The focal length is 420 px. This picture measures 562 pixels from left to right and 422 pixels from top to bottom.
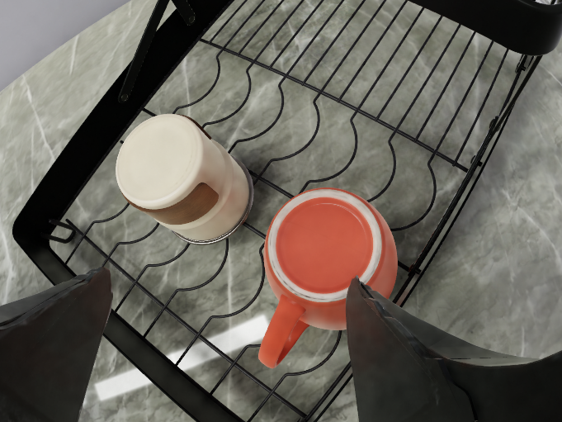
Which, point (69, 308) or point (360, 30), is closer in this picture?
point (69, 308)

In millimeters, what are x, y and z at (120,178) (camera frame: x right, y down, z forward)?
(-103, -21, 254)

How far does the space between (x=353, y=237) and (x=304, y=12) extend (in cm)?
29.3

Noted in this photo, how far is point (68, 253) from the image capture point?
37.3cm

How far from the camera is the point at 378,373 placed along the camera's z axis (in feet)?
0.36

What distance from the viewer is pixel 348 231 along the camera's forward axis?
0.20 meters

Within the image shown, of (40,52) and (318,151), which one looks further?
(40,52)

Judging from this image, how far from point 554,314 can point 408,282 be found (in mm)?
131

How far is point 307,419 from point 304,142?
0.731 feet

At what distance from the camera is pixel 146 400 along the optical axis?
1.049 feet

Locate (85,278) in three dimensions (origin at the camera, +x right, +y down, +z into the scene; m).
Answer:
(-0.062, 0.022, 0.123)

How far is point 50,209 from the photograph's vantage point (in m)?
0.34

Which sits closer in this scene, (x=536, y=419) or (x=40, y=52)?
(x=536, y=419)

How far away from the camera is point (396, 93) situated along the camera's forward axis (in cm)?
35.4

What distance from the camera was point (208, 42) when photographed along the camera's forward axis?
375 millimetres

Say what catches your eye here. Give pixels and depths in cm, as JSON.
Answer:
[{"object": "orange cup", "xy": [318, 253], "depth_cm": 20.0}, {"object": "cream cup", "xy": [199, 168], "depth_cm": 24.5}, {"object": "black dish rack", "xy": [156, 55], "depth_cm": 34.7}]

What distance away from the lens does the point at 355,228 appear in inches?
7.85

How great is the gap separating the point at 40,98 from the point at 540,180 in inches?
21.25
